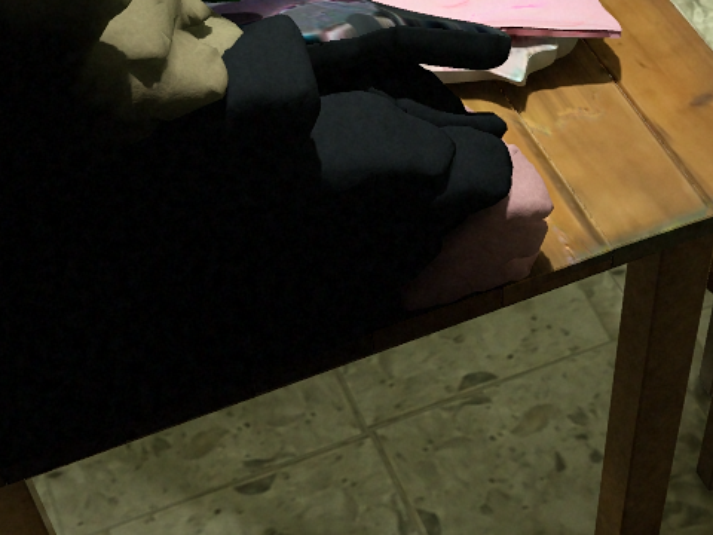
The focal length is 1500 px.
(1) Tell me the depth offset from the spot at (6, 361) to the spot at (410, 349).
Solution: Something like 111 cm.
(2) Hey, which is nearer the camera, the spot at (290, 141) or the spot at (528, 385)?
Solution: The spot at (290, 141) is nearer the lens.
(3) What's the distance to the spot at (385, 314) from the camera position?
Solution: About 114 cm.
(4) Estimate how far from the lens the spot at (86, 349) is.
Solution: 104 cm from the camera.
